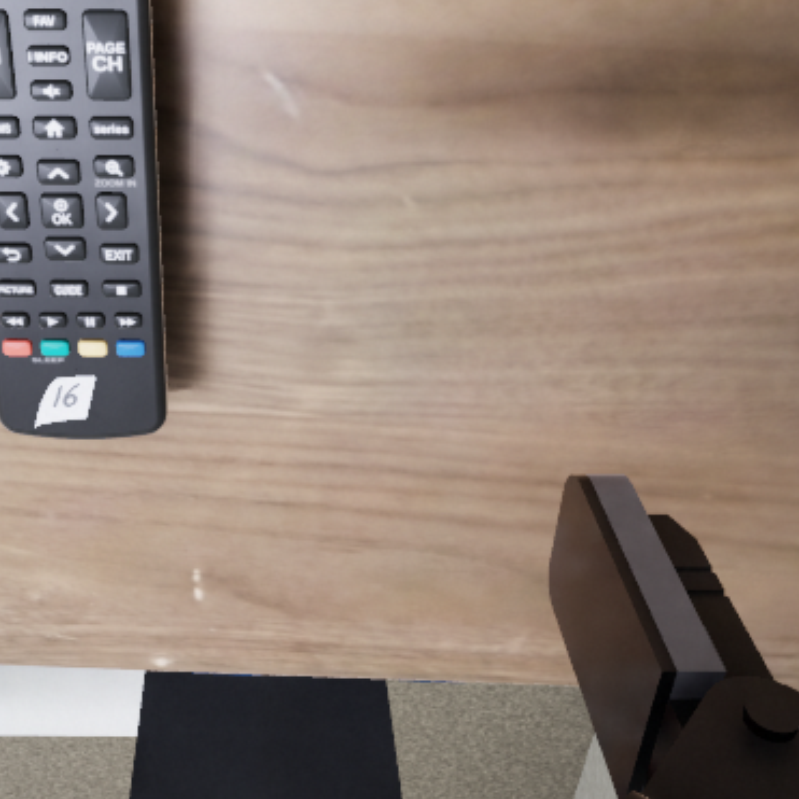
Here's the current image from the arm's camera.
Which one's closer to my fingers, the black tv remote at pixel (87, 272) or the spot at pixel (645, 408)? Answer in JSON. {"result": "black tv remote"}
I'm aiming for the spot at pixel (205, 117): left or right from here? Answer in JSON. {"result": "left"}
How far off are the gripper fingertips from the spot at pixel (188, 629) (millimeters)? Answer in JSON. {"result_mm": 207}
